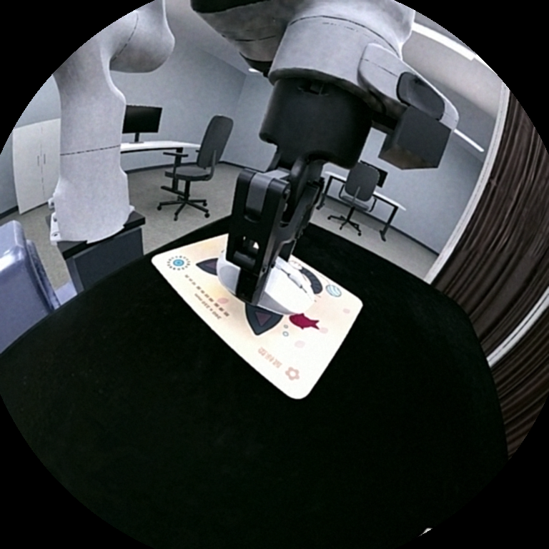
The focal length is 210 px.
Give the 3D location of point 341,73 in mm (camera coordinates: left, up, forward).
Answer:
(-35, 106, 68)

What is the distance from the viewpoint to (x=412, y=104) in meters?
0.067

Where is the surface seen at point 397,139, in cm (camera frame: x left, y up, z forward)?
(-6.2, 6.7, 7.5)

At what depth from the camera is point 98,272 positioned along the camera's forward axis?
25.8cm

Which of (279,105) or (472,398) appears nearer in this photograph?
(279,105)

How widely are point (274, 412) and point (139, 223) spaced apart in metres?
0.365

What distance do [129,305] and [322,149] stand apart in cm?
23.1

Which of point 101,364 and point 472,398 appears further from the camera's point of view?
point 472,398

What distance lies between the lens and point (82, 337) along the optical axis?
5.27 inches

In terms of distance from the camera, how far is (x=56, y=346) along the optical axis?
111mm

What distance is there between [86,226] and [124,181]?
0.348 ft

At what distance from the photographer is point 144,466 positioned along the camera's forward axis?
0.257ft

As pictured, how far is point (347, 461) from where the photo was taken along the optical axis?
11.7 cm

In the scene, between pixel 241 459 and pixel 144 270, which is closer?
pixel 241 459

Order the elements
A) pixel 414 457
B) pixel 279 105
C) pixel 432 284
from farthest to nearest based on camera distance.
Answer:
1. pixel 432 284
2. pixel 414 457
3. pixel 279 105

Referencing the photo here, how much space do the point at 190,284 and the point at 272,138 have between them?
192mm

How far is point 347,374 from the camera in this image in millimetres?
196

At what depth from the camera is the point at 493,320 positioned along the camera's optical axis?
395mm

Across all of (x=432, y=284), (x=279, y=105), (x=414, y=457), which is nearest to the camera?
(x=279, y=105)

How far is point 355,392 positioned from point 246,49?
1.204 ft

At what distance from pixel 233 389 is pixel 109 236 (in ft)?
0.977

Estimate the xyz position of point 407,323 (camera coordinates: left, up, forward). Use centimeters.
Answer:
(-22.9, -8.4, 29.9)

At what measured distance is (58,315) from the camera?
13.4cm
